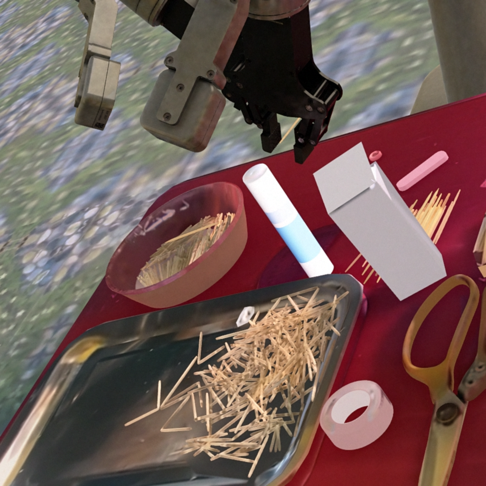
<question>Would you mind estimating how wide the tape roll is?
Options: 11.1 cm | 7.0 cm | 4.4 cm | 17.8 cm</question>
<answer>4.4 cm</answer>
